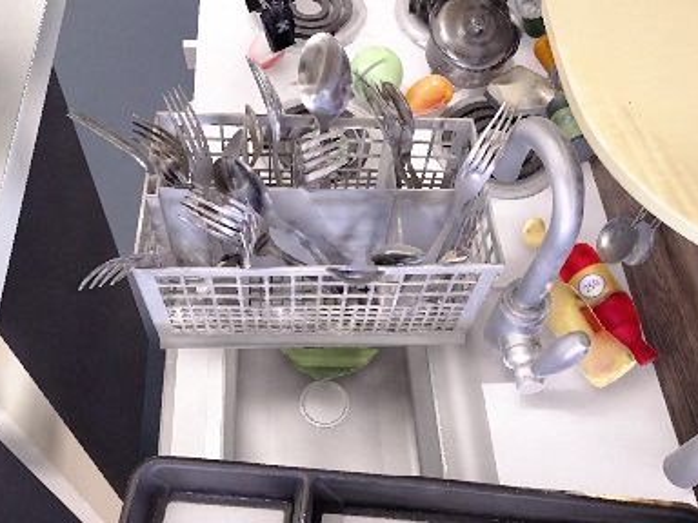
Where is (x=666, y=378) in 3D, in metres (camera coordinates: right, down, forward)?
(0.244, 0.090, 0.560)

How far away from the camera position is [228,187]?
0.479 meters

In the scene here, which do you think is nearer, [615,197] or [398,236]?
[398,236]

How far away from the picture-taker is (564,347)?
488 millimetres

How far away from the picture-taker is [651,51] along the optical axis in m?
0.428

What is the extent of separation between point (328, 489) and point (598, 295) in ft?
0.857

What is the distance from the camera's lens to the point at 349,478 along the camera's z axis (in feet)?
1.533

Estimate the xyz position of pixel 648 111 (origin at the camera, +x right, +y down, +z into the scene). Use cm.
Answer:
(16.5, -8.3, 40.0)

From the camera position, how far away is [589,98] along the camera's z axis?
0.402 m

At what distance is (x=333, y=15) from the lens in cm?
75.6

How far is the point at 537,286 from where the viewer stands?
0.499 m

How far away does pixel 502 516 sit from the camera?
0.500 m

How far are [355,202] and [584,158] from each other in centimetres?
27.4

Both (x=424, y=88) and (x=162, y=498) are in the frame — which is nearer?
(x=162, y=498)

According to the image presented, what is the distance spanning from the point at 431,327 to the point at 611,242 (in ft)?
0.526

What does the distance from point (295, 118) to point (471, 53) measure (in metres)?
0.239

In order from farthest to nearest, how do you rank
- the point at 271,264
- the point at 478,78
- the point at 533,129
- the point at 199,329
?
the point at 478,78 → the point at 271,264 → the point at 199,329 → the point at 533,129
